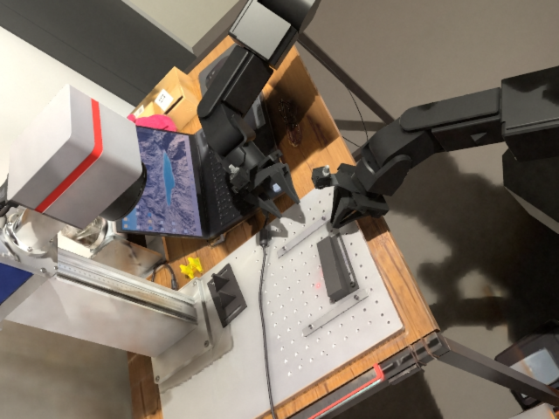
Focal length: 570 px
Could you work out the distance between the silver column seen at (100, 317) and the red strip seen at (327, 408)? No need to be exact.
Looks like 45 cm.
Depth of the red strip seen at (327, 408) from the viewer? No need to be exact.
Estimated at 94 cm.
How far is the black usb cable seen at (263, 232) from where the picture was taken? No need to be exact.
Its depth is about 116 cm.
